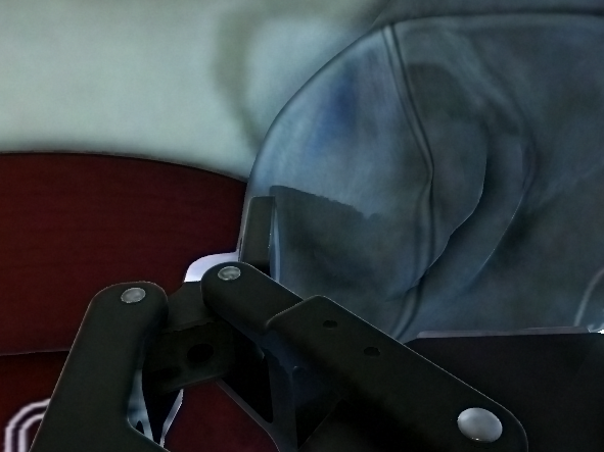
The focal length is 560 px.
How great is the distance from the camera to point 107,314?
10.3 centimetres

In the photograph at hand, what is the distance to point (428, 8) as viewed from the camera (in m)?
0.131

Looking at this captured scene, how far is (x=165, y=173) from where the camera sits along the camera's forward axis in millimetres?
164

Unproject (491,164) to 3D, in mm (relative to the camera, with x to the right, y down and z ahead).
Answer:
(45, -15, 131)

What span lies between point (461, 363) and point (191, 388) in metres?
0.141

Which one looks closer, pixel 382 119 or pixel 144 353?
pixel 144 353

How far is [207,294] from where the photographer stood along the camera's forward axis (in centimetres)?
10.9

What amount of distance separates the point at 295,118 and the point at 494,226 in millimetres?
57

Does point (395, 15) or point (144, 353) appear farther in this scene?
point (395, 15)

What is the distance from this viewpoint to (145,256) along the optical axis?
179 millimetres

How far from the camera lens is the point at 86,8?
0.127m

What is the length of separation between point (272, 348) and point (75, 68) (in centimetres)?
8.9

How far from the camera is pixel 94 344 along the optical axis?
0.314ft

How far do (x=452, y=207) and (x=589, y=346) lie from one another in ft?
0.151

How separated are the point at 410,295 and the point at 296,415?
50mm

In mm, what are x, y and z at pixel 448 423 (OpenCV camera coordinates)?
(18, 25, 71)

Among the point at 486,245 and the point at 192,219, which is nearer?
the point at 486,245

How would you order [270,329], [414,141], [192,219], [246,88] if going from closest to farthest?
1. [270,329]
2. [414,141]
3. [246,88]
4. [192,219]

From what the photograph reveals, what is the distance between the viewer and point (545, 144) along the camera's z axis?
131mm

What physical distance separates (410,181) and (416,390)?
0.070 metres

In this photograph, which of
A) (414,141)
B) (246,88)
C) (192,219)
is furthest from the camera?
(192,219)

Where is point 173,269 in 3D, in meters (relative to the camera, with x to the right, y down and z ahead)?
(-0.042, 0.014, 0.187)

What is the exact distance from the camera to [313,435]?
0.081 metres
